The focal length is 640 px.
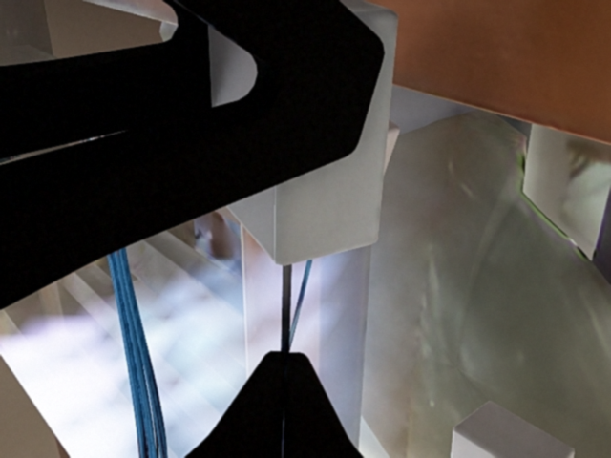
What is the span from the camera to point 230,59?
8.6 centimetres

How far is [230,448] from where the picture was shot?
75 mm

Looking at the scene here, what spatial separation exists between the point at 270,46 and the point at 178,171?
1.6cm

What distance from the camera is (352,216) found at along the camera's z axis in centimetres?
8.8

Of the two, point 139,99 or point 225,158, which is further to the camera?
point 139,99

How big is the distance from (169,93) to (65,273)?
0.040 meters

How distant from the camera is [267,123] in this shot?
69mm

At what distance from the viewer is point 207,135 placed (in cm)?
6.5

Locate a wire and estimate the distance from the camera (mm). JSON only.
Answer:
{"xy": [299, 304], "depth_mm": 223}

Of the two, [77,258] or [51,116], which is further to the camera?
[51,116]

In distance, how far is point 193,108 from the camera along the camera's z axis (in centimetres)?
9.6

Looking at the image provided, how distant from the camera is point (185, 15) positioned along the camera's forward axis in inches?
3.54

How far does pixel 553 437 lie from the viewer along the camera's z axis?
158mm

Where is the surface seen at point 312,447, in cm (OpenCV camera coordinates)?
(0.1, 2.6, 7.6)

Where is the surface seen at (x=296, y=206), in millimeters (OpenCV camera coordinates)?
(-1, -3, 83)

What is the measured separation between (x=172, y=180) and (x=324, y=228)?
0.027 meters
